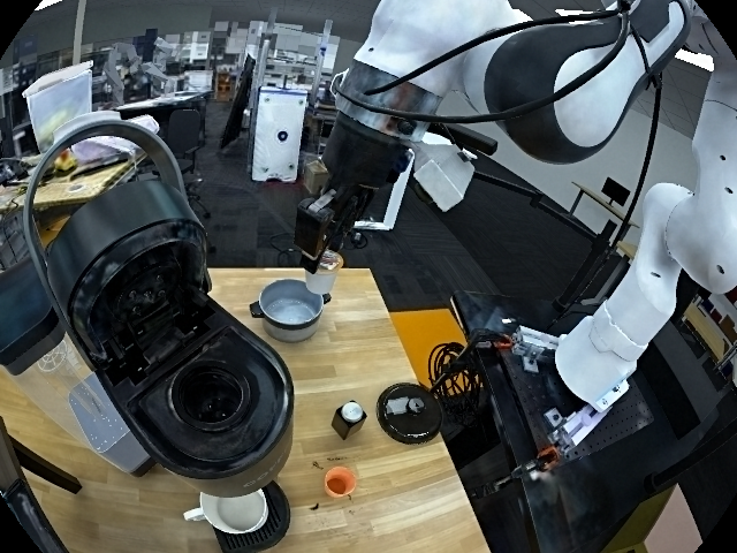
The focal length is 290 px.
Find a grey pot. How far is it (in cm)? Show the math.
Pixel: (286, 307)
Edges: (259, 295), (318, 324)
Size in the image = √((318 - 259)² + (324 - 295)²) = 66 px
Actual size ≈ 12.7 cm
Depth = focal length · actual size / size in the image = 290 · 12.7 / 66 = 55.8 cm
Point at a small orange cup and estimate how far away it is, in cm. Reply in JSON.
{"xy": [336, 478], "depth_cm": 35.7}
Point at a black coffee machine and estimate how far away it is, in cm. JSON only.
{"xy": [191, 381], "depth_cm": 17.1}
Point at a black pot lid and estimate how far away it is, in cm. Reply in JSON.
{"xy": [407, 407], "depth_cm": 45.4}
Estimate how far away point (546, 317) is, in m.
0.67
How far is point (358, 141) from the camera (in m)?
0.23
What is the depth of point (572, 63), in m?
0.10
